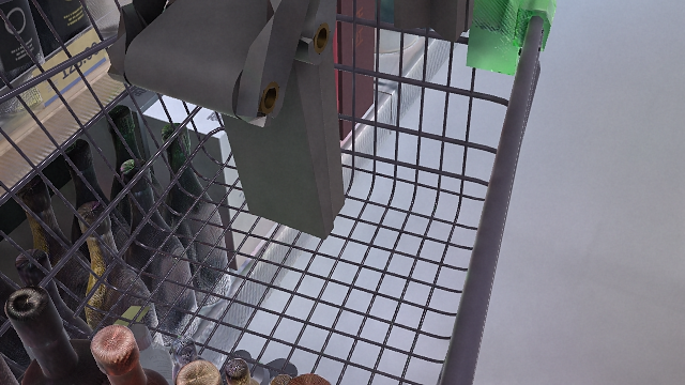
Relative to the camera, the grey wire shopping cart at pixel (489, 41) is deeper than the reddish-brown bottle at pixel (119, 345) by 6.2 inches.
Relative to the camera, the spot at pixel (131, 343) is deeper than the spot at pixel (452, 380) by 9.9 inches.
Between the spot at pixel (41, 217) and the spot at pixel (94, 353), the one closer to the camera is the spot at pixel (94, 353).
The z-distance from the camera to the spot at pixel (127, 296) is 39.9 inches.
